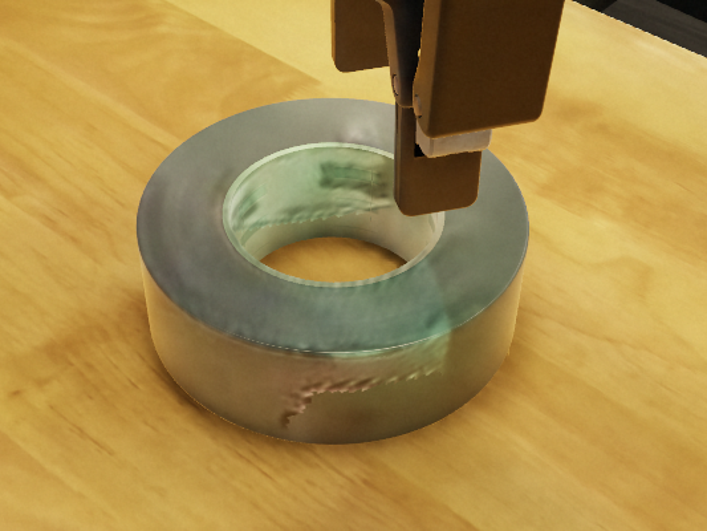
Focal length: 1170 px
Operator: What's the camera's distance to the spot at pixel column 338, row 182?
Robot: 45.9 cm.
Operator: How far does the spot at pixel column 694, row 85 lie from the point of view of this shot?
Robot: 56.4 cm.
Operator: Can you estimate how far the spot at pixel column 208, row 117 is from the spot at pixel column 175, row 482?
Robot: 20.5 cm.
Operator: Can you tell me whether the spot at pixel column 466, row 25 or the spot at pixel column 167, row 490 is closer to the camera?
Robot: The spot at pixel column 466, row 25.
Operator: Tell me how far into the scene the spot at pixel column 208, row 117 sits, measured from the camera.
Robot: 53.8 cm.
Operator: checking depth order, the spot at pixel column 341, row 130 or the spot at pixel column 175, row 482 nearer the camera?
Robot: The spot at pixel column 175, row 482.
